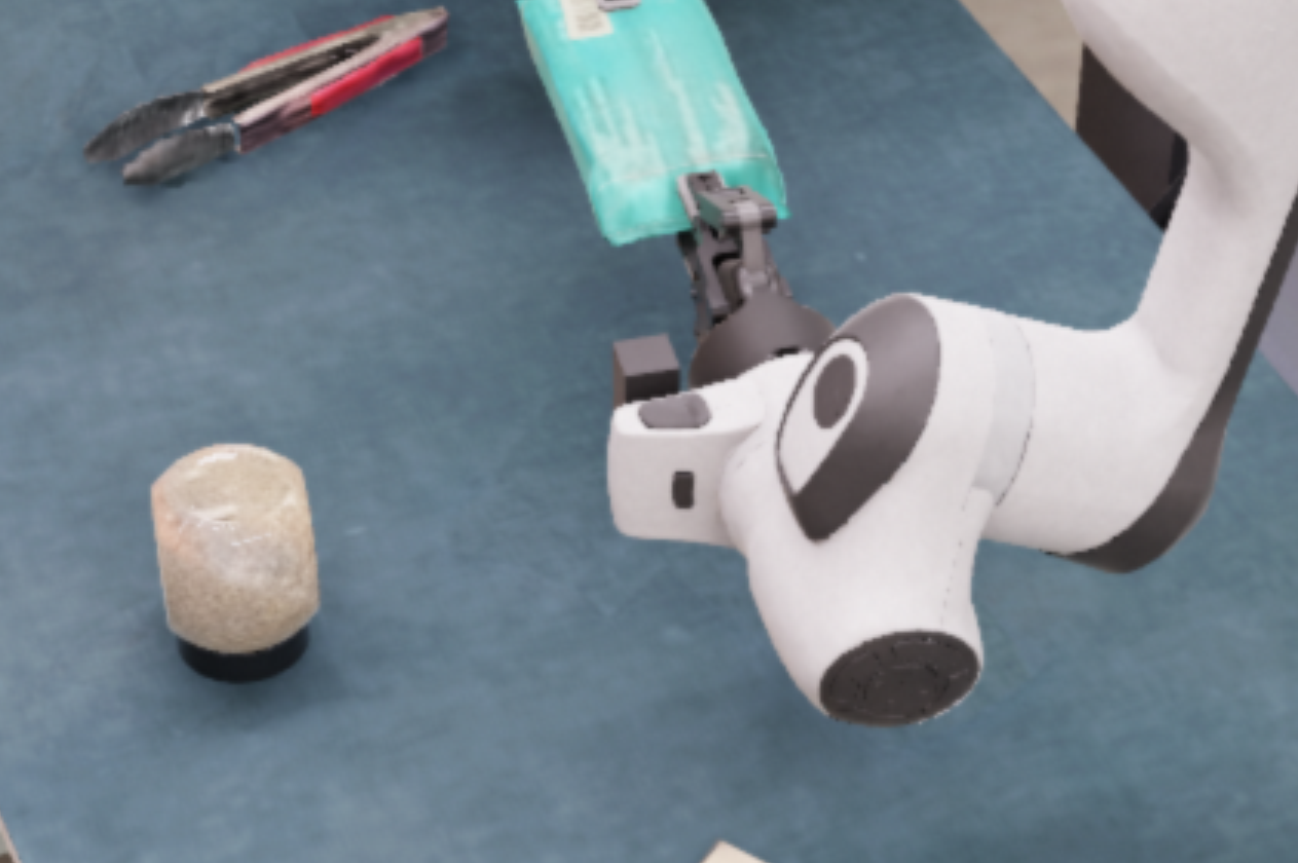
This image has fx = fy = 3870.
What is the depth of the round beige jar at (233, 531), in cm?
183.3
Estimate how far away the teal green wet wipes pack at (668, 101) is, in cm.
198.8
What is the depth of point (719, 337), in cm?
176.4
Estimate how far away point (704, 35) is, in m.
1.953
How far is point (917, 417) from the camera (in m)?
1.588
